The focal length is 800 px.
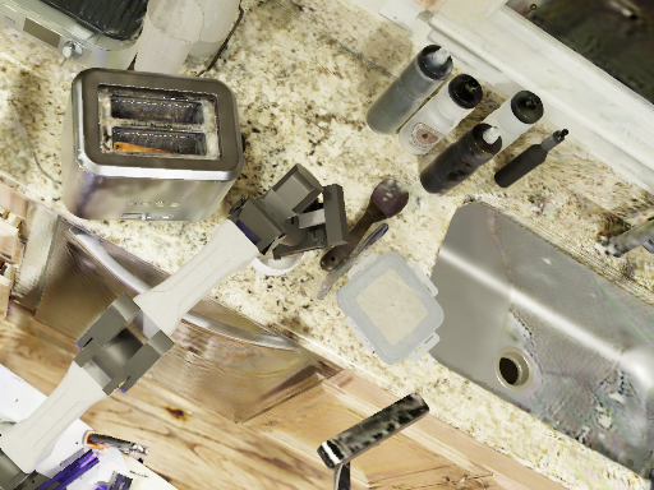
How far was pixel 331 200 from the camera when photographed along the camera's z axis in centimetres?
121.3

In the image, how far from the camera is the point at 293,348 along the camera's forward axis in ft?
4.985

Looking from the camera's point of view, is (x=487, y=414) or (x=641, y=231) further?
(x=641, y=231)

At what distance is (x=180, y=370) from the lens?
6.330 feet

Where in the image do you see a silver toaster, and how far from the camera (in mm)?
(134,188), 1229 mm

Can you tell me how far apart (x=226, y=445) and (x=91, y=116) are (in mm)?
1274

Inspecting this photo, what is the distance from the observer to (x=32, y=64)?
4.595ft

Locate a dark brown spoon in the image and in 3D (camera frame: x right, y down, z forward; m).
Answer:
(380, 202), at (0.105, -0.085, 1.581)

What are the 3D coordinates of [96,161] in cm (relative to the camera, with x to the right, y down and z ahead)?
(-33.7, -12.2, 116.9)

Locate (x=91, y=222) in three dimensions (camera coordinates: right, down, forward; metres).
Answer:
(-0.396, -0.038, 1.345)

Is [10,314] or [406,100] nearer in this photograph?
[406,100]

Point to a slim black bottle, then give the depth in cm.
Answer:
(529,160), 161.7 cm

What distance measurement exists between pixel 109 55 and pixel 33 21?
0.440 feet

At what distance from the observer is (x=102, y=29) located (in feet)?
4.503

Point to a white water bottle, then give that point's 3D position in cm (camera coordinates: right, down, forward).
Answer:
[528,114], at (38.3, -24.9, 152.3)

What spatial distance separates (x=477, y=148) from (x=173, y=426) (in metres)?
1.201

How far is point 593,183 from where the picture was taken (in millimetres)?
1758

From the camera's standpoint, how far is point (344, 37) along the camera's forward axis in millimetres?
1671

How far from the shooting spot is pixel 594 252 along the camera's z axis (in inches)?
69.31

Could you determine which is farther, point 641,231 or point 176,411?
point 176,411

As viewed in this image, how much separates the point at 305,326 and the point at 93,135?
0.499 m

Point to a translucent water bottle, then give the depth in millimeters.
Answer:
(427, 133), 1574 millimeters
